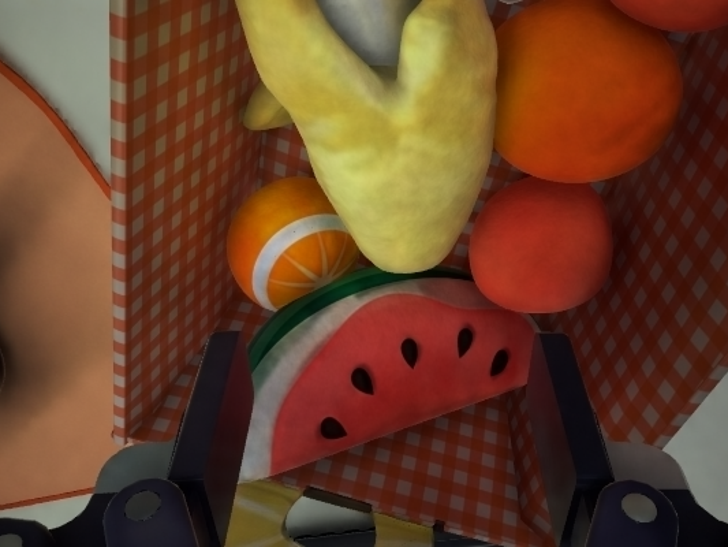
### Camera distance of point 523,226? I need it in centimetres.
23.0 cm.

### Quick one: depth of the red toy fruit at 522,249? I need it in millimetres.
227 mm.

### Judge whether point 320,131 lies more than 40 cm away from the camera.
Nope.

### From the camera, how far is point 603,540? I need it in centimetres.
9.6 cm.

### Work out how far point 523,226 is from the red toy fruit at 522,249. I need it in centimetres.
0.8 cm.

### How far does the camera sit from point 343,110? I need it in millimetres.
188 mm.

